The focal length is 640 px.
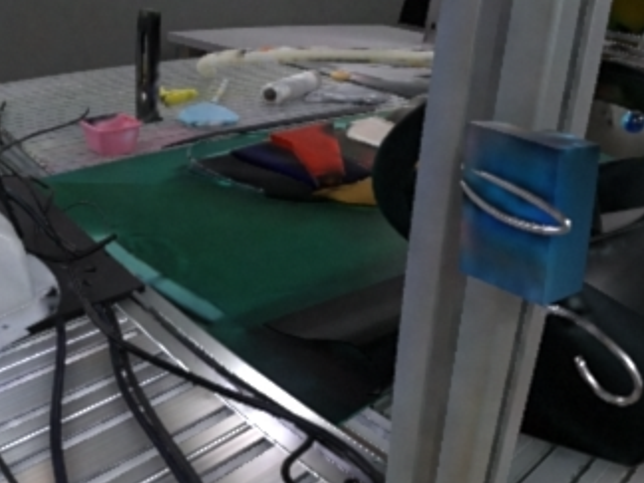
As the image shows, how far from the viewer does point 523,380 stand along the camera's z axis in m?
0.173

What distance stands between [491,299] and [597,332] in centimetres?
2.9

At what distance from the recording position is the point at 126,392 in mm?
402

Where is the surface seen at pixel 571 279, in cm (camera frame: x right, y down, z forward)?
(5.5, 0.8, 13.3)

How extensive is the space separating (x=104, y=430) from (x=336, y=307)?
27.3 cm

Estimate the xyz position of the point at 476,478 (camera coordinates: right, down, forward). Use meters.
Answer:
(0.042, 0.069, 0.172)

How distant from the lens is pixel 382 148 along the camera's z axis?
504 millimetres

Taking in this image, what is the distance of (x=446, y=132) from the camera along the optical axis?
14.3 cm

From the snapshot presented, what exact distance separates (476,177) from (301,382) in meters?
0.393

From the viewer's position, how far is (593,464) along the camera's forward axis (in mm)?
418

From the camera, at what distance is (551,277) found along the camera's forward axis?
0.128 meters

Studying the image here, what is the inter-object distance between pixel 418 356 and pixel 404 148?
335 mm

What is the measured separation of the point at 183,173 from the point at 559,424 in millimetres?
661

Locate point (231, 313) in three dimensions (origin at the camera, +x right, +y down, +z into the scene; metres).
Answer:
(-0.085, 0.065, 0.590)

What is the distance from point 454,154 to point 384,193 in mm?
398

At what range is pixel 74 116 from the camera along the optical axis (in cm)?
119.6

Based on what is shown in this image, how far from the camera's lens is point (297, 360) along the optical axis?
20.76 inches

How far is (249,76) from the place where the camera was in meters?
1.613
